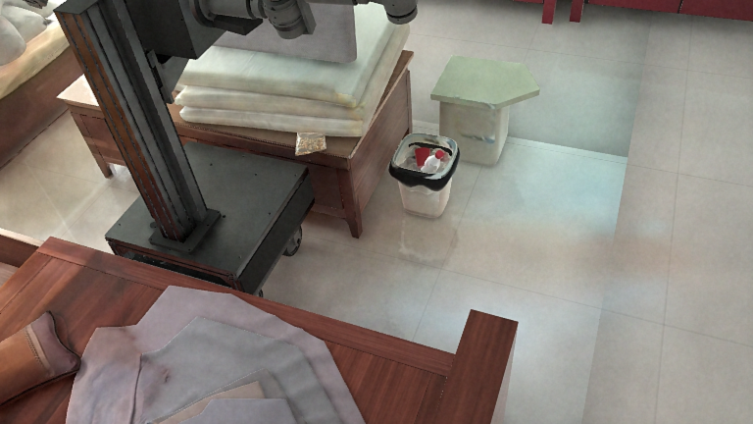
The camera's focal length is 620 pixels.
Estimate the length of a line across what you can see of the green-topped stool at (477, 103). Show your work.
Actual span ~ 37.2 cm
Edges: (438, 78), (507, 122)
Apparent span = sqrt((507 - 438)**2 + (122 - 78)**2) = 82 px
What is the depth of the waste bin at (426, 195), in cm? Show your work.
Actual span ~ 33.6 cm
Edges: (410, 212), (431, 134)
Apparent span = sqrt((431 - 410)**2 + (212 - 134)**2) = 81 px
Distance from the camera = focal length * actual span / apparent span = 620 * 33.6 / 81 = 257.2 cm
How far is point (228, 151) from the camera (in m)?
2.335
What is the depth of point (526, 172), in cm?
272.9
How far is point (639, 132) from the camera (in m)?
2.849
